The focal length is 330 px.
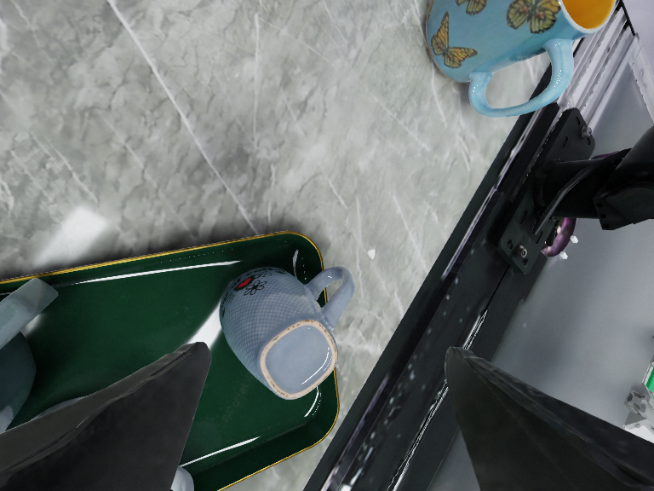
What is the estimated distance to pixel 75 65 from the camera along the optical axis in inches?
7.93

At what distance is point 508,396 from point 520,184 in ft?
1.304

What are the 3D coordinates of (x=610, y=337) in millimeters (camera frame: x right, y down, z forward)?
(458, 148, 540)

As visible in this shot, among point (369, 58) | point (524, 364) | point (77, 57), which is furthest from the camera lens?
point (524, 364)

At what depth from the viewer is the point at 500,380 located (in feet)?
0.285

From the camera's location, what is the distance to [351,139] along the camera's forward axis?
0.291 m

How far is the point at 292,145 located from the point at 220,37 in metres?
0.088

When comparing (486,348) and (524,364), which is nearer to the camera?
(486,348)

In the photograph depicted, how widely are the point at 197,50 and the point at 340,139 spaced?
12.2 centimetres

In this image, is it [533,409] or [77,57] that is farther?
[77,57]

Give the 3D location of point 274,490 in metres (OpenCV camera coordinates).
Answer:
(-0.046, 0.217, 0.297)

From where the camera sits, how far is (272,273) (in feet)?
0.796

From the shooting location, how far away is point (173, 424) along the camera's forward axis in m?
0.096

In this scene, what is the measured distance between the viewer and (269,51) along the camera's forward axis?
0.251 meters

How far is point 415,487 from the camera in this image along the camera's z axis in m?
0.371

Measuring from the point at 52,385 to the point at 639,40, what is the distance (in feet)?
2.533

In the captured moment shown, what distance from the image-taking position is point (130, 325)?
0.227 metres
